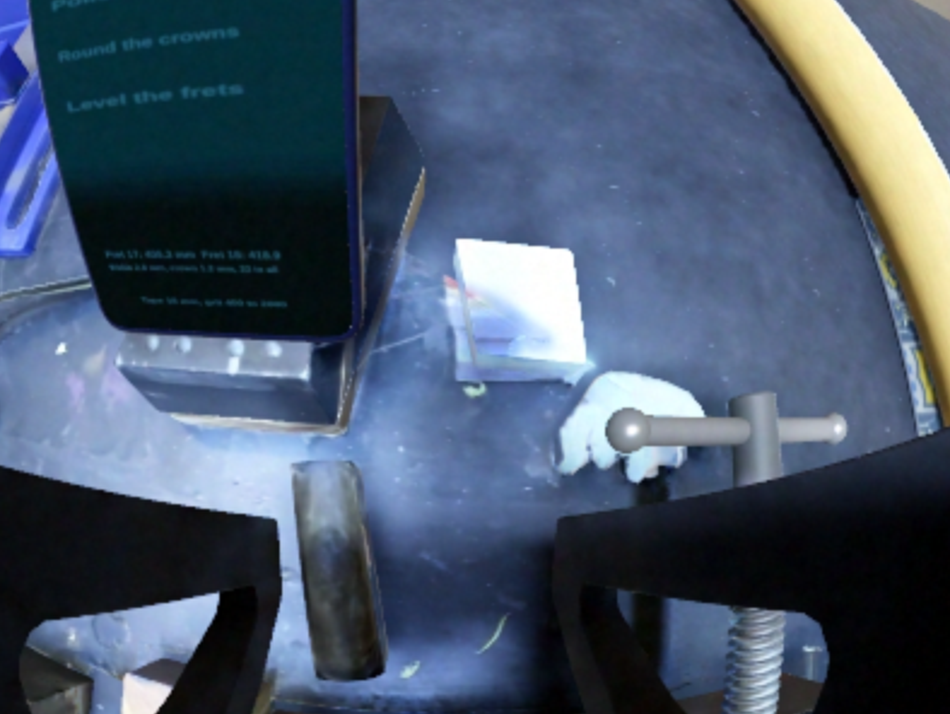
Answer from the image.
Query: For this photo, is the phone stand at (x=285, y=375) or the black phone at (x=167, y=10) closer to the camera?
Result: black phone
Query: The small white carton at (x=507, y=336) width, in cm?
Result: 4.0
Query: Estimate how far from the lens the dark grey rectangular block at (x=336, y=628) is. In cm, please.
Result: 12.3
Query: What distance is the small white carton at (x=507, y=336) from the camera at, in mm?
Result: 176
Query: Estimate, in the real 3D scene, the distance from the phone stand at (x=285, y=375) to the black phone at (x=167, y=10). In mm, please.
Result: 89
